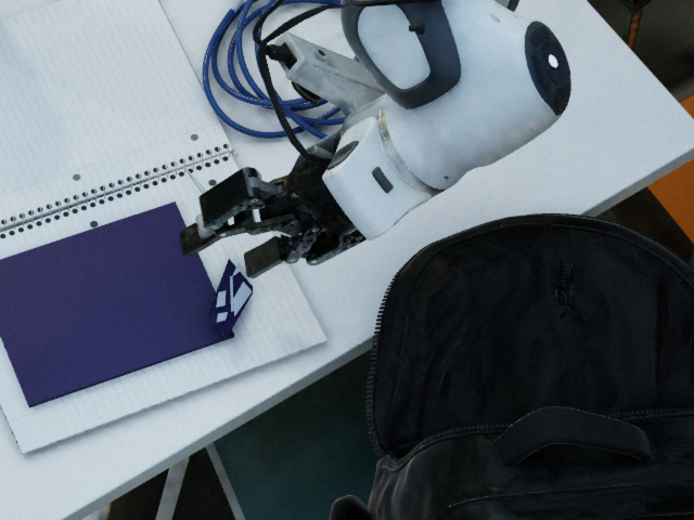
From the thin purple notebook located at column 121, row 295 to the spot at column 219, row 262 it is 0.09 meters.
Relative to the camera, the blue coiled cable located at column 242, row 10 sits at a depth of 2.69 meters.
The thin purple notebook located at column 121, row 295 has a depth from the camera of 2.57 meters.
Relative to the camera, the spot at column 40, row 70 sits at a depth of 2.70 meters.
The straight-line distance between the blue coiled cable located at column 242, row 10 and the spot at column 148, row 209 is 0.20 meters.
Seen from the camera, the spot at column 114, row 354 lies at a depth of 2.54 meters.
